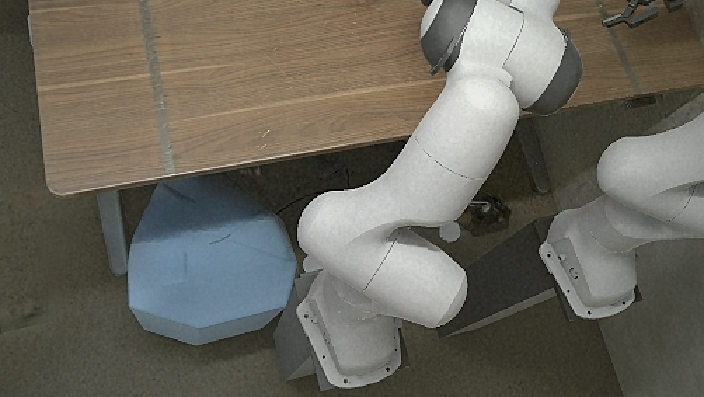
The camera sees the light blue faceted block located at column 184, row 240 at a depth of 1.71 m.
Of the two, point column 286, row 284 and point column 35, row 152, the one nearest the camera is point column 286, row 284.
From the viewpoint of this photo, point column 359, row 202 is 0.91 m away.
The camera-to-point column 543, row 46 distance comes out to 0.84 m.
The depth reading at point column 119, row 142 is 1.32 m.
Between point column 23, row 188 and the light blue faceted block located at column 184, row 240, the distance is 0.73 m.
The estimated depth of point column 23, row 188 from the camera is 2.12 m.
